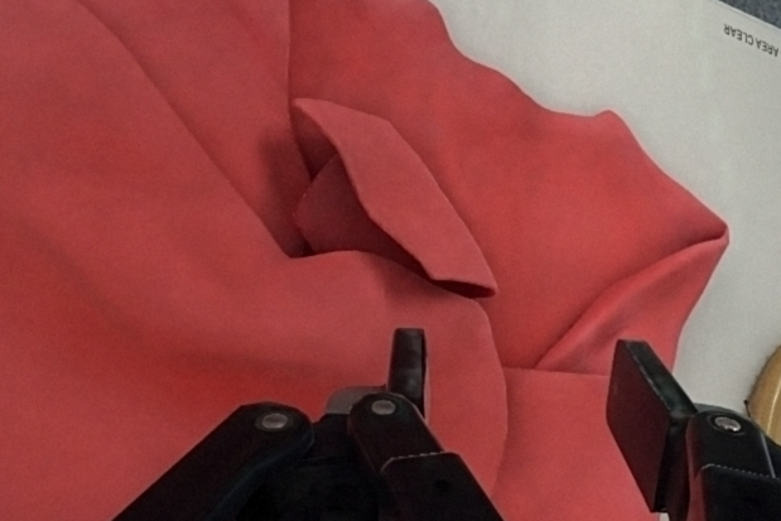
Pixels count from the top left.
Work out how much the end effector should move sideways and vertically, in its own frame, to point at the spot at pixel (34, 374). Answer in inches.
It's 5.3 inches to the left and 0.8 inches down in the gripper's frame.
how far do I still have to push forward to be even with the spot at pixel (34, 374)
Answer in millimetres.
Approx. 35 millimetres.
